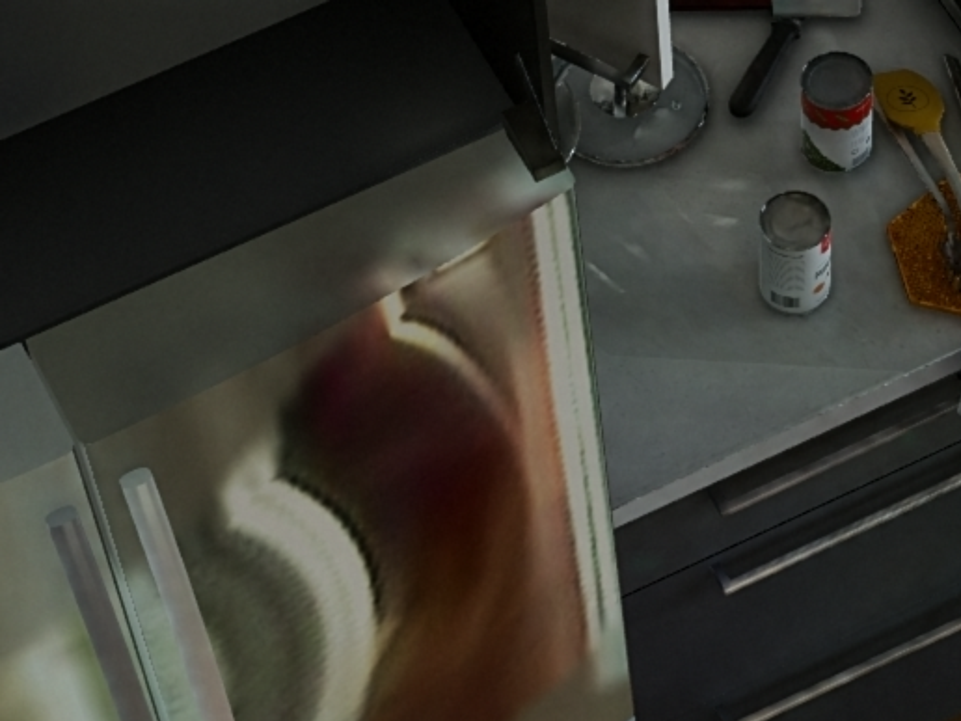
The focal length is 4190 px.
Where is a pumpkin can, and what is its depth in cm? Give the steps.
Location: (794, 226)
Edges: (795, 190), (795, 314)
Apparent size = 314 - 190 = 124 px
Real size ≈ 13.3 cm
Depth = focal length · real size / apparent size = 4190 · 13.3 / 124 = 449.4 cm
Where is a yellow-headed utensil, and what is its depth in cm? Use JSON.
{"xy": [920, 95], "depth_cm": 443.5}
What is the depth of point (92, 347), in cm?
332.8
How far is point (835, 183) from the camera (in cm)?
439.9
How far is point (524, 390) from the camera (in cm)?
356.1
